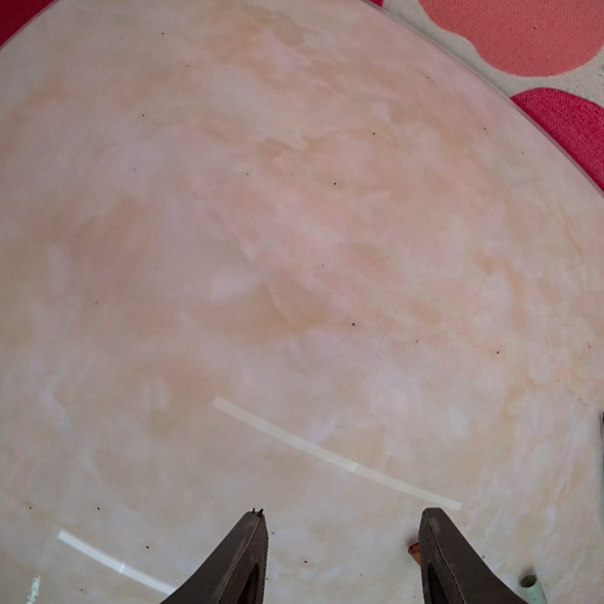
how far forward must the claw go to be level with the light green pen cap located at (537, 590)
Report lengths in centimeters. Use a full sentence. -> The remaining forward travel before the fingers are even with the light green pen cap located at (537, 590) is 4.9 centimeters.
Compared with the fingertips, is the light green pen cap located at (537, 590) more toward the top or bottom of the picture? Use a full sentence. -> The light green pen cap located at (537, 590) is closer to the bottom edge than the fingertips.
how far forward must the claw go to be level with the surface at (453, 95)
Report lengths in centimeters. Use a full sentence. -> The remaining forward travel before the fingers are even with the surface at (453, 95) is 23.0 centimeters.
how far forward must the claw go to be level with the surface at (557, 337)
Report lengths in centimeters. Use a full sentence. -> The remaining forward travel before the fingers are even with the surface at (557, 337) is 16.1 centimeters.
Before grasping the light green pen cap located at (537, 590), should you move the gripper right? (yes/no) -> Yes.
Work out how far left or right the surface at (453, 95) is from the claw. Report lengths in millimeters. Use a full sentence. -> The left-right offset of the surface at (453, 95) with respect to the end effector is 85 millimeters right.
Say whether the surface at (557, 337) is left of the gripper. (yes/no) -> No.
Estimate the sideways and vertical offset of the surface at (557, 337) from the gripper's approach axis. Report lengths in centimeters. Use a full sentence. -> The sideways and vertical offset from the gripper's axis to the surface at (557, 337) is 15.8 centimeters right and 2.0 centimeters down.
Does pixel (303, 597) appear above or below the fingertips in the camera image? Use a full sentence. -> In the camera image, pixel (303, 597) is below the fingertips.
